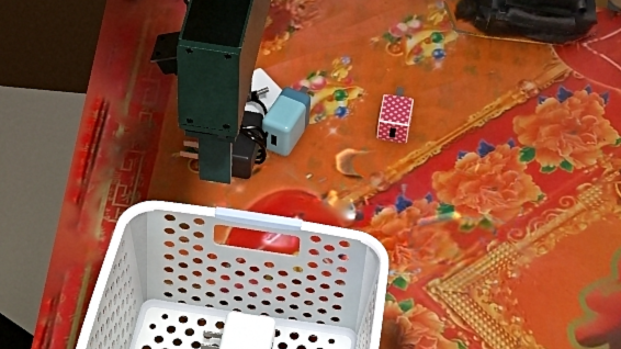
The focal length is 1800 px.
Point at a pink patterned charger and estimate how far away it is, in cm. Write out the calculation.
Pixel: (395, 121)
Endpoints: (380, 111), (411, 116)
Size in the image = sqrt((411 - 380)^2 + (116 - 111)^2) = 31 px
True size ≈ 2.7 cm
Depth = focal length * true size / size in the image = 1800 * 2.7 / 31 = 156.8 cm
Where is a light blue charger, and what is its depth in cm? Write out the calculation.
Pixel: (283, 139)
Endpoints: (267, 149), (307, 87)
Size in the image = sqrt((307 - 267)^2 + (149 - 87)^2) = 74 px
True size ≈ 6.9 cm
Depth = focal length * true size / size in the image = 1800 * 6.9 / 74 = 167.8 cm
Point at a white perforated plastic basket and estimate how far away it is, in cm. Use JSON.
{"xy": [139, 225], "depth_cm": 140.7}
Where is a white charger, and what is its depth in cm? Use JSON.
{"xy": [238, 339], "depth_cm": 142.0}
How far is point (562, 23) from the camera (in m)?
1.68
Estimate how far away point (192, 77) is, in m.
1.25
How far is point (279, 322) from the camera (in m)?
1.47
